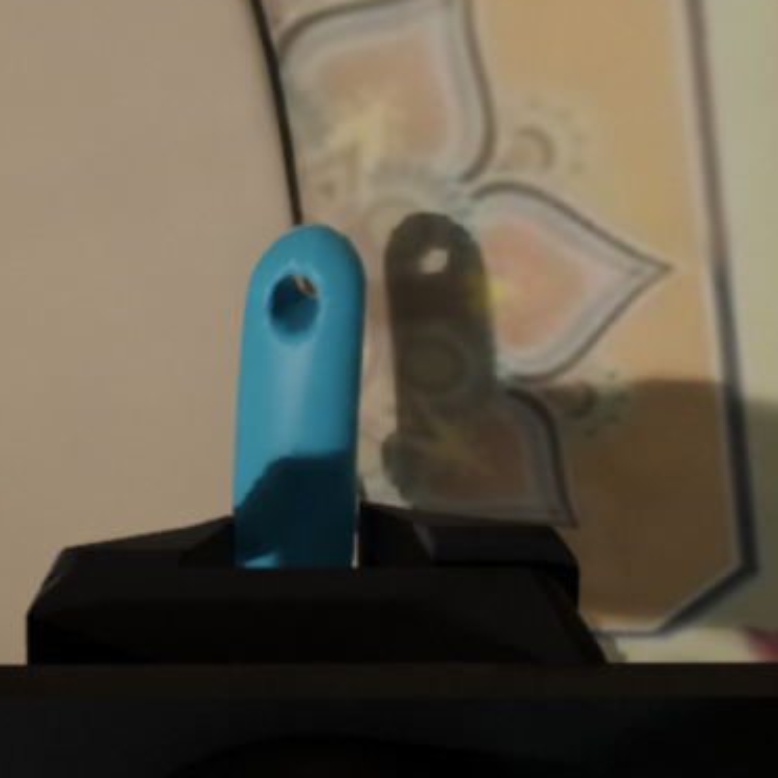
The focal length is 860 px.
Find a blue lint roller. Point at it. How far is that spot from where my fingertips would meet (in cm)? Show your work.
Where the fingertips would meet: pixel (297, 537), depth ≈ 19.4 cm
Blue lint roller: pixel (279, 491), depth ≈ 17.0 cm
Ahead = object depth − fingertip depth = 17.0 − 19.4 = -2.4 cm
Right of the fingertips ≈ -0.4 cm
Down from the fingertips ≈ -1.6 cm
Total distance = √(ahead² + right² + down²) = √((-2.4)² + (-0.4)² + (-1.6)²) = 2.9 cm
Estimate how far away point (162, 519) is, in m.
0.294
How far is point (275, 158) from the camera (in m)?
0.222
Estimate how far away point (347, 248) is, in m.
0.171
